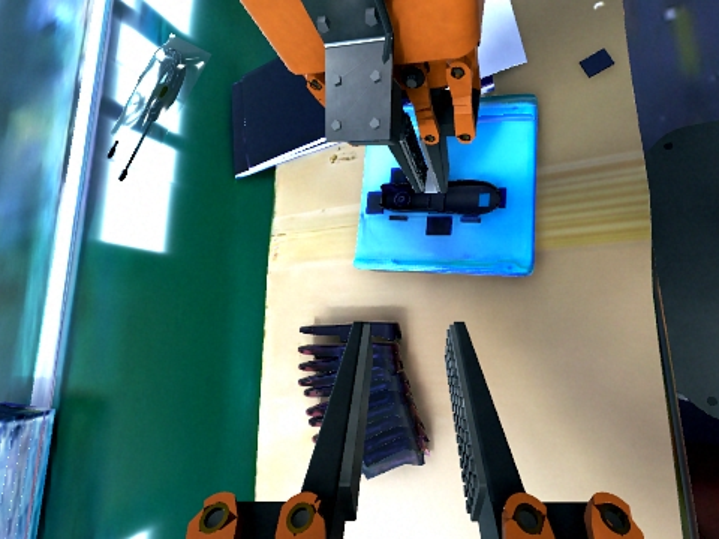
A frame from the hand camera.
Query: Judge whether the black rectangular panel at (240, 132) lies more than 280 millimeters away from the camera.
A: Yes B: No
Result: A
Query: point (483, 213) or the bagged coiled cable at (149, 92) nearer to camera
A: point (483, 213) B: the bagged coiled cable at (149, 92)
Result: A
Query: What's the depth of point (53, 337) in this frame?
A: 380 millimeters B: 566 millimeters C: 1254 millimeters D: 843 millimeters
Result: B
Query: dist the black rectangular panel at (240, 132) to point (53, 337)?
A: 49 millimeters B: 212 millimeters C: 102 millimeters D: 438 millimeters
Result: D
Query: Which is closer to where the photo was taken from, point (204, 382) or point (599, 430)?
A: point (599, 430) B: point (204, 382)
Result: A
Query: What's the camera depth reading for point (670, 479)?
A: 107 millimeters B: 188 millimeters
Result: B
Query: The bagged coiled cable at (149, 92) from point (483, 213), distance?
A: 526 millimeters B: 359 millimeters
Result: A
